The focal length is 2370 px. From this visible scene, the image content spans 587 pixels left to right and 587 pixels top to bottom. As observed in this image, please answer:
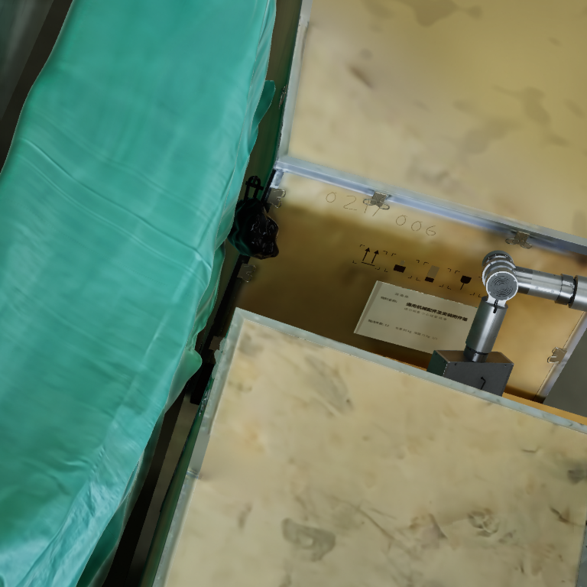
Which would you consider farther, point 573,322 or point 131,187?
point 573,322

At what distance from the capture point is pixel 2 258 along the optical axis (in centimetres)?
361.8

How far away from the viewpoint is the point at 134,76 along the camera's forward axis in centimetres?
382.1

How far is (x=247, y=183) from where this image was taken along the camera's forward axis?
4237 millimetres

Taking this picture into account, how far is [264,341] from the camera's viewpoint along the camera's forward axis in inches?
153.20

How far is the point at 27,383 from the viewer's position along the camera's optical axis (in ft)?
11.64

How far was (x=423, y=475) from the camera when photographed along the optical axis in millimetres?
3799

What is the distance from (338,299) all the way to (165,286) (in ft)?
2.36

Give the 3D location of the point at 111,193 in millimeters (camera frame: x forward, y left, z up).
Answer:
(3775, 290, 159)

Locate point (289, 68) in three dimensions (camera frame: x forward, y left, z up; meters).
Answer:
(4.333, 0.008, 0.412)

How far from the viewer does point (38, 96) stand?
379.7 centimetres

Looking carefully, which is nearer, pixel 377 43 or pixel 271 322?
pixel 271 322

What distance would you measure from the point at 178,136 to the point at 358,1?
30.50 inches

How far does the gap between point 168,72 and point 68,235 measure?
1.069 feet

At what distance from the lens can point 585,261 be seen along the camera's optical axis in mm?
4252

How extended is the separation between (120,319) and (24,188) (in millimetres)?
254
